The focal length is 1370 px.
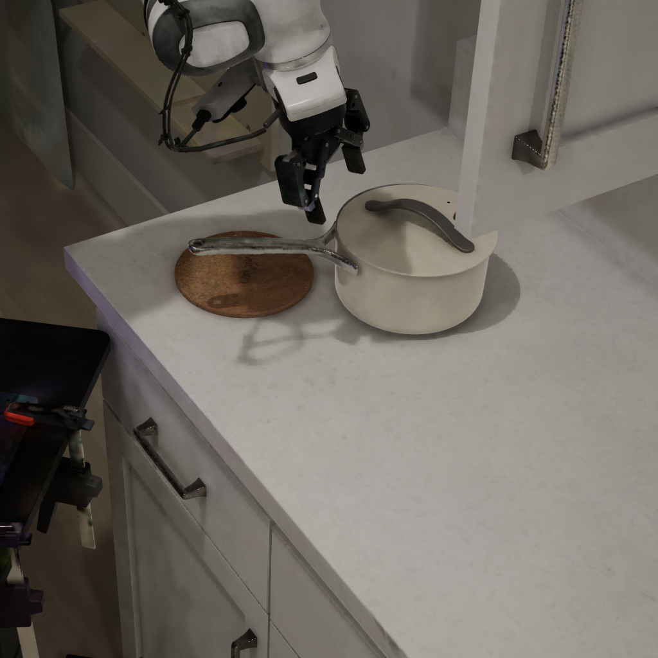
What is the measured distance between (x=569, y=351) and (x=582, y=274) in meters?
0.168

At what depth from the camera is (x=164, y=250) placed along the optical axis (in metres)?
1.849

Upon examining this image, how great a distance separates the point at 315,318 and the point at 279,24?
47.6 cm

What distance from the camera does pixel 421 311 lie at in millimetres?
1686

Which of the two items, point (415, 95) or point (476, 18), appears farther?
point (415, 95)

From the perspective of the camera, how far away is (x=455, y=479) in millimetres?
1532

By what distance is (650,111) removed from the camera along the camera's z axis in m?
1.014

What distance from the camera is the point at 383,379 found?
166.0 centimetres

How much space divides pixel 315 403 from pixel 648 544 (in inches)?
16.36

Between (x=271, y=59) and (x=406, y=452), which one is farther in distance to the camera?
(x=406, y=452)

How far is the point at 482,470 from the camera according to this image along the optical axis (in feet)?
5.069

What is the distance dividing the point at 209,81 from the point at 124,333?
3.959 ft

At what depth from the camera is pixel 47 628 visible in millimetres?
2514

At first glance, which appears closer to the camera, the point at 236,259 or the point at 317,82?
the point at 317,82

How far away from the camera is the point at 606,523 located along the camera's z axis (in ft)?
4.883

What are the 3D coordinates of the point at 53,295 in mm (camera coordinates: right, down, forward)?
(-662, -81, 3288)

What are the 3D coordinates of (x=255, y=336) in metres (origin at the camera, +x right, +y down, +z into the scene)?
(-0.092, 0.009, 1.714)
